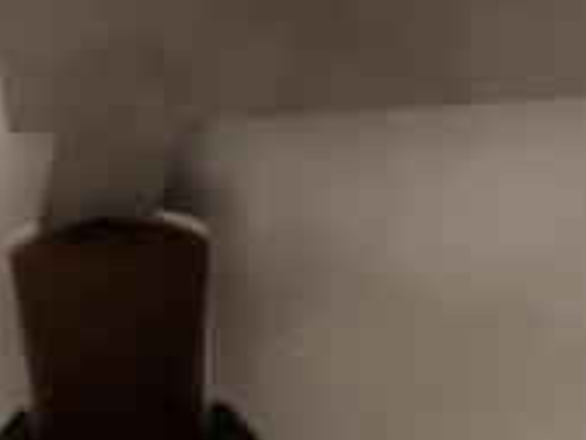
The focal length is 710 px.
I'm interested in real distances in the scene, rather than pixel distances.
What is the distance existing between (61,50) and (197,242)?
2.8cm

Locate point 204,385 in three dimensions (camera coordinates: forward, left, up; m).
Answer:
(0.095, 0.012, -0.022)

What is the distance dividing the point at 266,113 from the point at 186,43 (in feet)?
0.041

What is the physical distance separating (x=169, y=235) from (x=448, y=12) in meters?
0.040

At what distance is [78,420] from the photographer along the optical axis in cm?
8.7

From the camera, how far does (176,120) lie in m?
0.082

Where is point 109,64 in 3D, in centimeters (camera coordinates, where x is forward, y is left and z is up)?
(7.7, 2.0, 1.7)

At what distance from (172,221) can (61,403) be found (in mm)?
27

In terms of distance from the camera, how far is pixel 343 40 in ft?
0.268

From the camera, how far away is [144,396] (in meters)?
0.087

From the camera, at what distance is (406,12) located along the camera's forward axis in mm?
82

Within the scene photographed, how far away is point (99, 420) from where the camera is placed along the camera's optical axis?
87mm

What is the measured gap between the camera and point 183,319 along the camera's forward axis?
8.6cm

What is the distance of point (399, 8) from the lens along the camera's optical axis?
81mm

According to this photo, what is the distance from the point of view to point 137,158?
83mm

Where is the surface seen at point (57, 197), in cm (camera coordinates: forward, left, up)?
(8.2, 2.8, 0.3)
